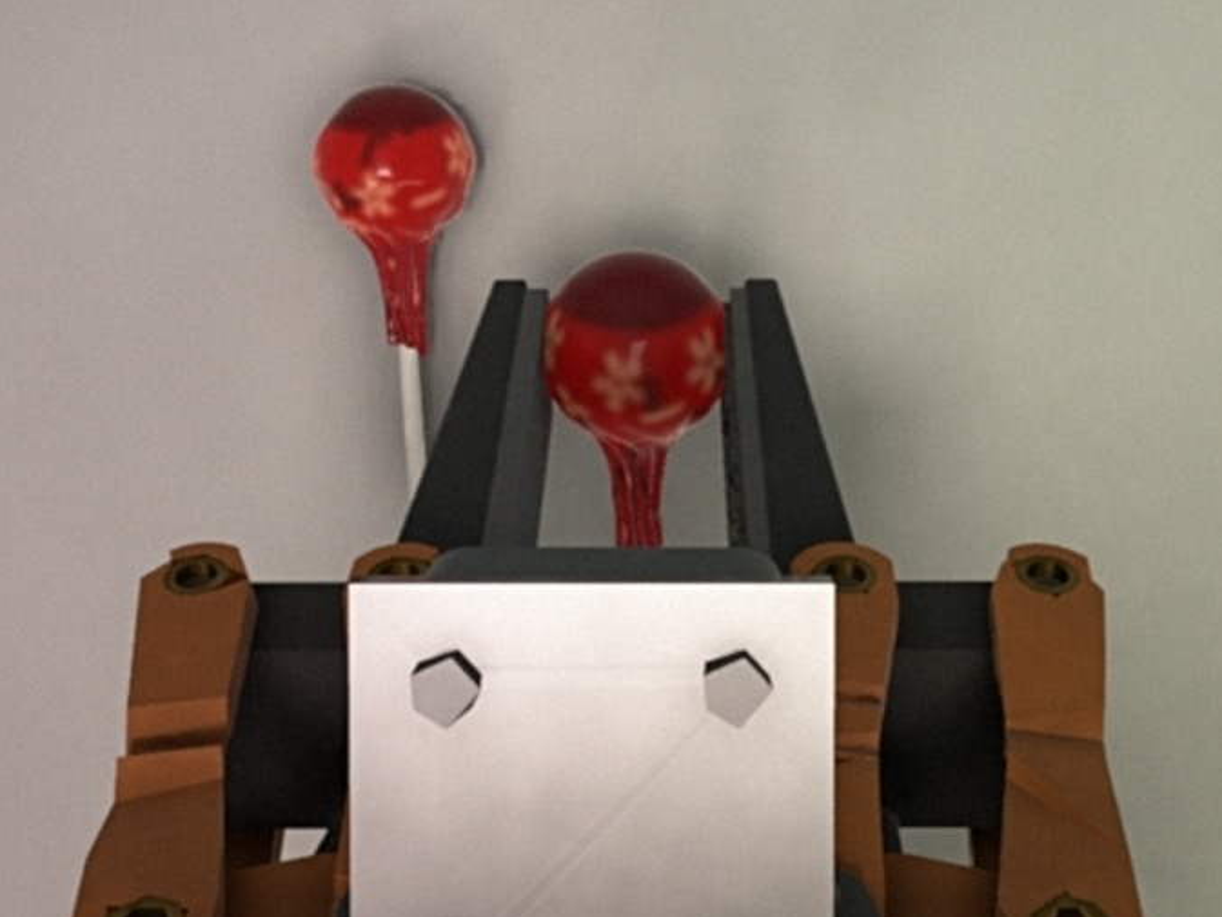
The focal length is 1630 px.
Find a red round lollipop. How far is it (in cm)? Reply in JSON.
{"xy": [656, 365], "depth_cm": 20.6}
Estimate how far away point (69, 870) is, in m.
0.302
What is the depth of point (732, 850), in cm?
9.1
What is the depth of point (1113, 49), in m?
0.279
